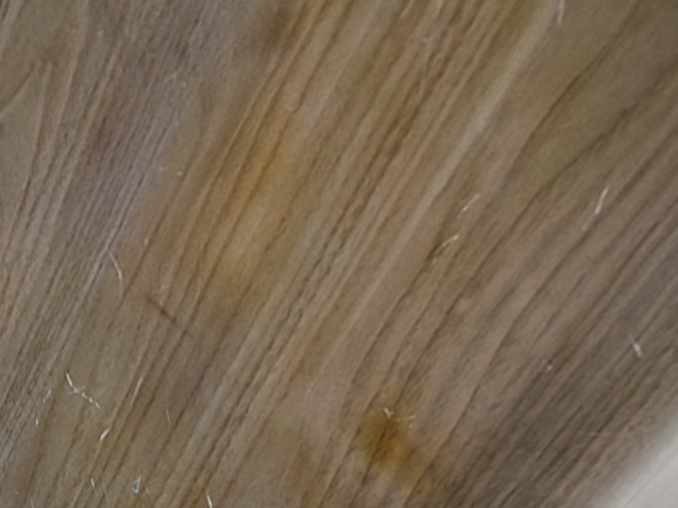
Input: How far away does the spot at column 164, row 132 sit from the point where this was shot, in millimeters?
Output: Maybe 436 millimeters.
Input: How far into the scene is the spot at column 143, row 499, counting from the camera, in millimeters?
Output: 487 millimeters, roughly.
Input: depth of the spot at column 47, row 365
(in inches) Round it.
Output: The spot at column 47, row 365 sits about 19 inches away.
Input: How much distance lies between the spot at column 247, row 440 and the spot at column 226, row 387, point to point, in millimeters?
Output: approx 21 millimeters
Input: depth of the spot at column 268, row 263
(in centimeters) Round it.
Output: 43 centimeters from the camera.
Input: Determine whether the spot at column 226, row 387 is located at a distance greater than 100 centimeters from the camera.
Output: no
